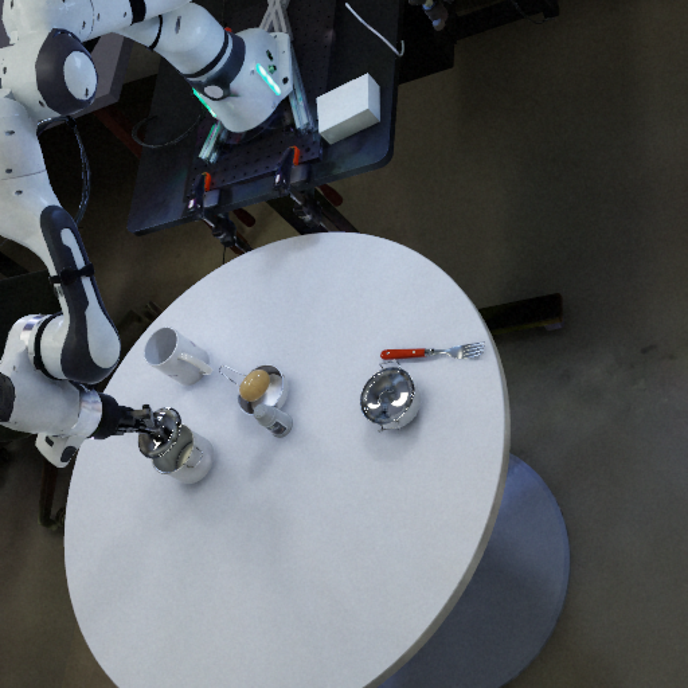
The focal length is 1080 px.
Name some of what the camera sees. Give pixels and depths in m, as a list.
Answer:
- fork [454,351]: 1.773 m
- white mug [168,360]: 1.976 m
- low steel pot [395,423]: 1.750 m
- white box [364,109]: 1.903 m
- metal cookware [171,432]: 1.837 m

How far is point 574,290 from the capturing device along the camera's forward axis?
2.58 metres

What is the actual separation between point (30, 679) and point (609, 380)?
174.8 cm

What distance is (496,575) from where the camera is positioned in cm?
234.5

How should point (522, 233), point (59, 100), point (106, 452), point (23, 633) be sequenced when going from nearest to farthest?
1. point (59, 100)
2. point (106, 452)
3. point (522, 233)
4. point (23, 633)

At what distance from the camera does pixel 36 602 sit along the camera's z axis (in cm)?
304.4

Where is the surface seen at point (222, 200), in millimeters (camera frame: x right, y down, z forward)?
(-233, -274, 2061)

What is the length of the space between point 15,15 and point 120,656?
106.5cm

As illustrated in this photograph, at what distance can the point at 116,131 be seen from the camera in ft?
9.03

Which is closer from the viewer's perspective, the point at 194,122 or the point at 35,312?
the point at 194,122

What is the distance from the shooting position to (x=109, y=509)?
2.03 metres

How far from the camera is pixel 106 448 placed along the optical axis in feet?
6.89

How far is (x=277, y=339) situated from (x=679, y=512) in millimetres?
921

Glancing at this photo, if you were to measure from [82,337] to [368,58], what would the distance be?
0.83 meters

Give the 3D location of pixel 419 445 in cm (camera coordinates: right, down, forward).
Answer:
(12.2, 16.3, 173.5)

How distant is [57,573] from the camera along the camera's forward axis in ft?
10.02

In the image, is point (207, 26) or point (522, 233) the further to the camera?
point (522, 233)

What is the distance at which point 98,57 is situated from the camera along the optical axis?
2699 millimetres
